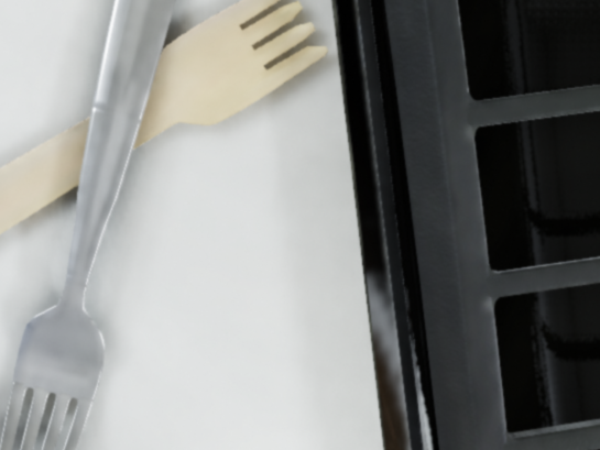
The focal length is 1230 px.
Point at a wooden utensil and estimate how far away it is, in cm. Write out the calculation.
Location: (225, 85)
Edges: (189, 30), (238, 112)
Size in pixels = √((238 − 189)² + (112 − 30)²) = 96 px
Actual size ≈ 2.8 cm
Distance from the camera = focal length × actual size ÷ size in pixels = 1230 × 2.8 ÷ 96 = 35.9 cm
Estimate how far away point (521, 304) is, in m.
0.422
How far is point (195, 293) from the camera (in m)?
0.391
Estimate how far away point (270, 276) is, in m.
0.392
